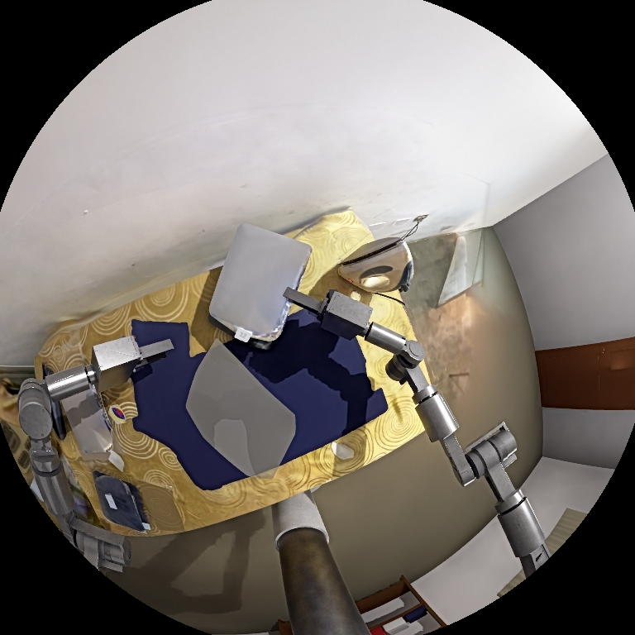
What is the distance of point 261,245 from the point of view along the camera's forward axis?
0.536 meters

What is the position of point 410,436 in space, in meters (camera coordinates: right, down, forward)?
(0.299, 0.384, 0.631)

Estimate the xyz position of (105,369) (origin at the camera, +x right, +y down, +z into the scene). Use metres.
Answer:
(-0.331, 0.081, 0.245)

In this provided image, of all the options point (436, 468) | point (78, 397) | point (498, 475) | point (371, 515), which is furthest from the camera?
point (436, 468)

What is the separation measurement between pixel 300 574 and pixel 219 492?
0.329 m

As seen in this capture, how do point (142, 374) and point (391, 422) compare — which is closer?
point (142, 374)

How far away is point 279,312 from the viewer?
0.498m

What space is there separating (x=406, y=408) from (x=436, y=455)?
4.520 ft

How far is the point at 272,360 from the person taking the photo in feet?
1.903

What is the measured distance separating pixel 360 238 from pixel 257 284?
15.10 inches

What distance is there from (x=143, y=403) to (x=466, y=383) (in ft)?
6.988

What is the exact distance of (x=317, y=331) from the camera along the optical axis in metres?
0.618

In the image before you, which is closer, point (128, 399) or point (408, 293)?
point (128, 399)

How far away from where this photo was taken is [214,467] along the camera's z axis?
1.619 ft

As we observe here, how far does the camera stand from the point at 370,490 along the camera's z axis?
132.1 cm

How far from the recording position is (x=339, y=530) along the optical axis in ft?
3.980

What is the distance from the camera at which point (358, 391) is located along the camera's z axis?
0.614 m
